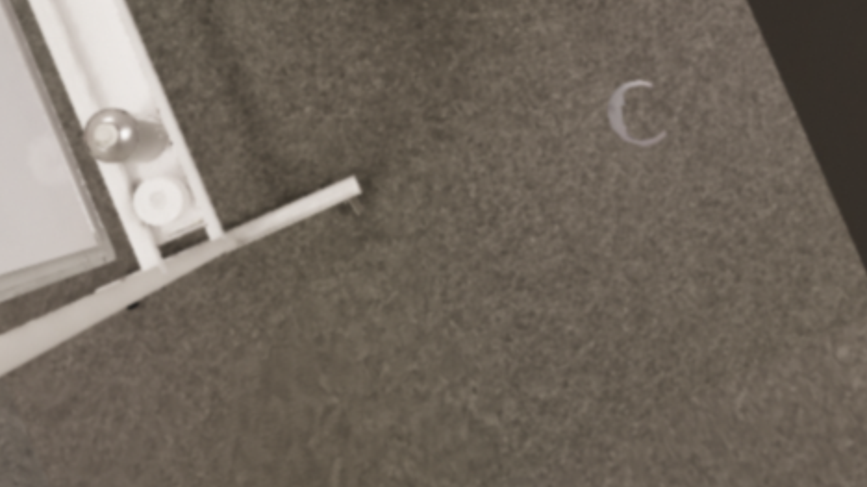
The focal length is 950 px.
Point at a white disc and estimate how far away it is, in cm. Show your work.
Pixel: (158, 191)
Edges: (133, 200), (188, 200)
Span in the image = 188 − 133 = 55 px
Actual span ≈ 6.9 cm
Depth = focal length × actual span / span in the image = 950 × 6.9 / 55 = 119.2 cm
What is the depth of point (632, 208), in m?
1.976
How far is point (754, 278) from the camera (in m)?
1.983
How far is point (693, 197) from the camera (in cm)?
198.3
